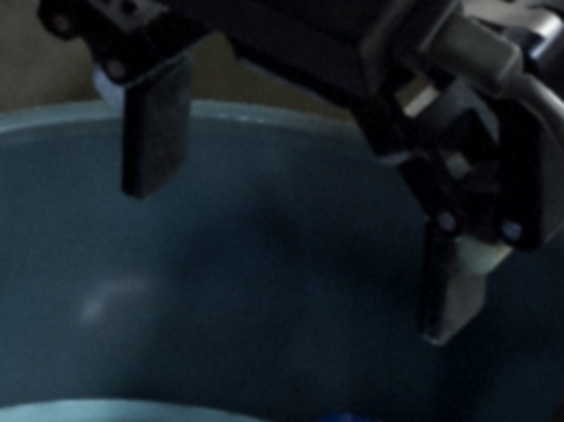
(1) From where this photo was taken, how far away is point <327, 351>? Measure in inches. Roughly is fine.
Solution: That's 44 inches.
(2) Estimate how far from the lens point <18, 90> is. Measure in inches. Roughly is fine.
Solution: Point <18, 90> sits about 47 inches away.
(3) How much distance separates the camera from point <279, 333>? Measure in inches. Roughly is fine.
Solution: About 44 inches from the camera.
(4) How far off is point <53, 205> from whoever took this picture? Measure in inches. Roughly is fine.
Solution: Around 43 inches.
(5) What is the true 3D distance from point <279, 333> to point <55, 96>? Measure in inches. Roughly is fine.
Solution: I get 6 inches.
